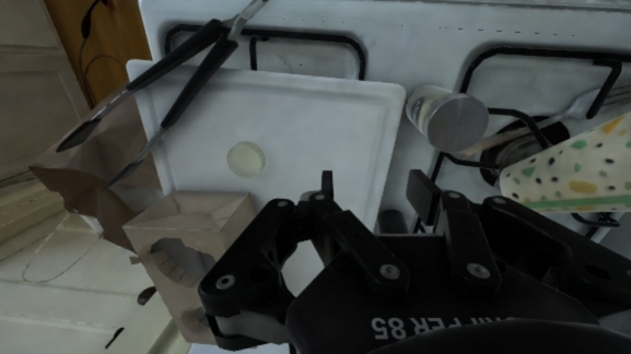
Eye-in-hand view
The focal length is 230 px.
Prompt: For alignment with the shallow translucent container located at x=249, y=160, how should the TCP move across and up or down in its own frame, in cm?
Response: 11.9 centimetres to the left, then 2.3 centimetres down.

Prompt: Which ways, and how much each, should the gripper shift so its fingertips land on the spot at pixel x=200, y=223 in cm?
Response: 16.3 centimetres to the left, then 7.4 centimetres down, then 5.2 centimetres forward.

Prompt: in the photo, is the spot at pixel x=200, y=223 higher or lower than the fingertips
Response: Lower.

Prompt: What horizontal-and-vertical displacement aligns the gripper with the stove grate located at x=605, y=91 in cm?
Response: 22.6 centimetres to the right, then 5.5 centimetres up.

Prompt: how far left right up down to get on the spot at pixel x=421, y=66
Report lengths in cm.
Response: 7.1 centimetres to the right, then 7.7 centimetres up.

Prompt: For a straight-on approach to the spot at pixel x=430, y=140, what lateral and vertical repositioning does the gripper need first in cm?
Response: 5.4 centimetres to the right, then 2.0 centimetres up.

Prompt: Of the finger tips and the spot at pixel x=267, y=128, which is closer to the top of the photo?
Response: The spot at pixel x=267, y=128.

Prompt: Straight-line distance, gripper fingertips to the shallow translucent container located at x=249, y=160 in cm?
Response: 16.2 centimetres.

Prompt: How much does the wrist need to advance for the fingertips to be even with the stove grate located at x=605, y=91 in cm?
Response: 8.0 centimetres.

